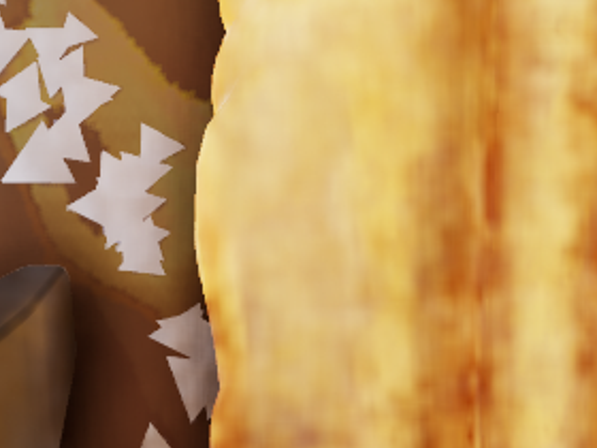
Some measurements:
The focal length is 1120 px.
1. Determine whether the spot at pixel (86, 24) is positioned at a distance of less than 2 inches from the camera. (yes/no)
No.
2. Figure out whether the spot at pixel (201, 99) or the spot at pixel (512, 400) is nearer the camera.
The spot at pixel (512, 400).
3. The spot at pixel (30, 259) closer than 3 inches to the lens? (yes/no)
No.
